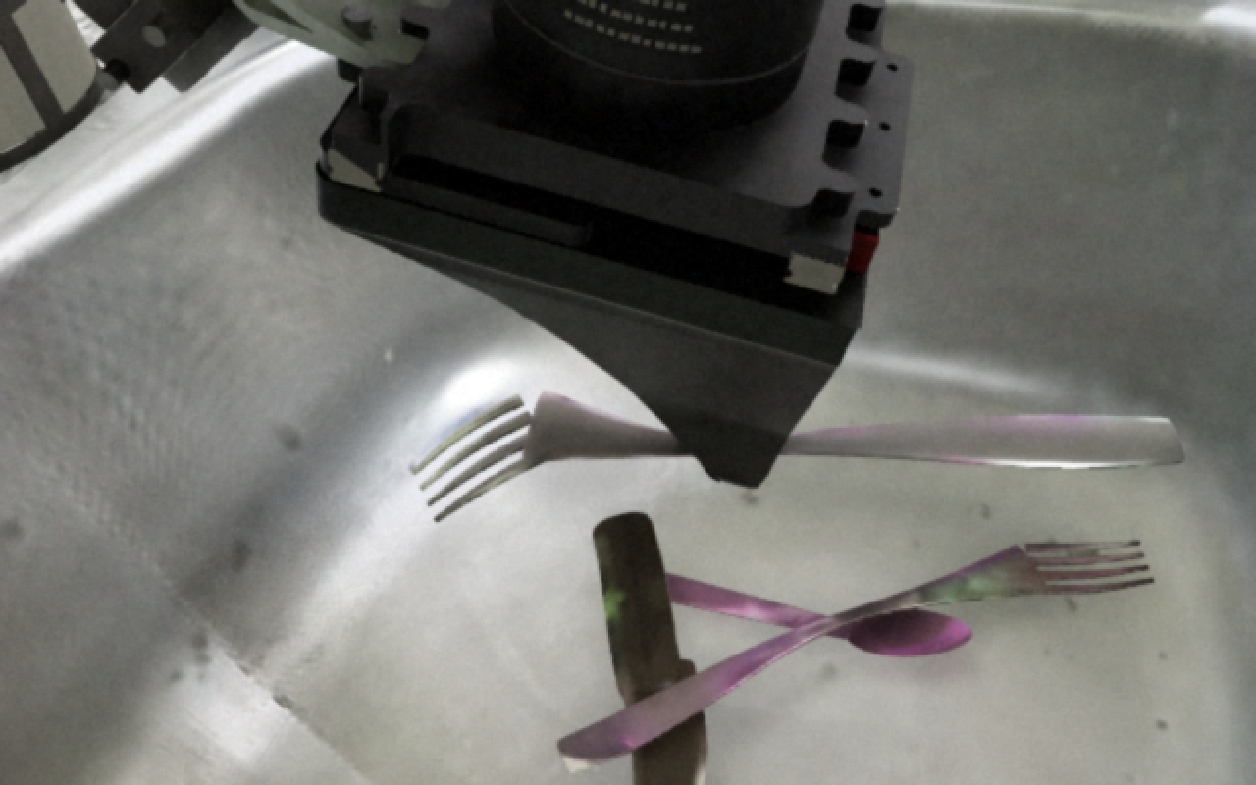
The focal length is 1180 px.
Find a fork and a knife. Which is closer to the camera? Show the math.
Fork: at (591, 748), depth ≈ 34.2 cm
Knife: at (640, 566), depth ≈ 38.8 cm
Comparison: 34.2 < 38.8
Answer: fork
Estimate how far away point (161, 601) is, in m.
0.38
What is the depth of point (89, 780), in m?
0.35
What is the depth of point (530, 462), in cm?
28.7
